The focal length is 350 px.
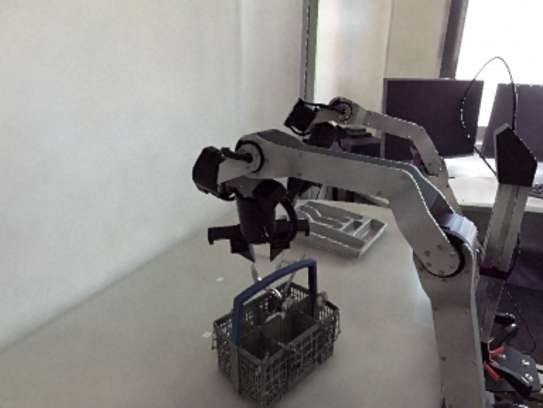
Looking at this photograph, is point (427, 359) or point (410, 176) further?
point (427, 359)

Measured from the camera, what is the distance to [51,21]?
779mm

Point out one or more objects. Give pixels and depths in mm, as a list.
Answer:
- gray cutlery organizer (325, 223): 1416 mm
- gray cutlery basket (249, 339): 660 mm

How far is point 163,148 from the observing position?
1.134 m

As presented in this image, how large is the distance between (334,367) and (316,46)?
1.244 meters

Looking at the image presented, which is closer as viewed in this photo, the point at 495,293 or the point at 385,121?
the point at 495,293

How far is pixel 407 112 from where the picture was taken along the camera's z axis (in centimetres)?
190.7

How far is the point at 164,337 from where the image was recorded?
2.684ft

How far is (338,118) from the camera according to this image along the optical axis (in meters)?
0.781

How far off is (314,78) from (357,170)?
1.230 metres

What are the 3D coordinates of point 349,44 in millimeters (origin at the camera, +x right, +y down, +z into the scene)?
(459, -927, 2039)

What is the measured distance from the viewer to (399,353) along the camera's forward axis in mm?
768

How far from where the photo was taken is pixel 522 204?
1.828ft

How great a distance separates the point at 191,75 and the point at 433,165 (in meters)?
0.826

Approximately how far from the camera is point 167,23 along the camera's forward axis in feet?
3.492

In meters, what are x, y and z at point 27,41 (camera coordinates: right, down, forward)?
(-0.505, -0.336, 0.745)

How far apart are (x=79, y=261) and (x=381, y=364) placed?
783 millimetres

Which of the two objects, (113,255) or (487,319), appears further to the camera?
(113,255)
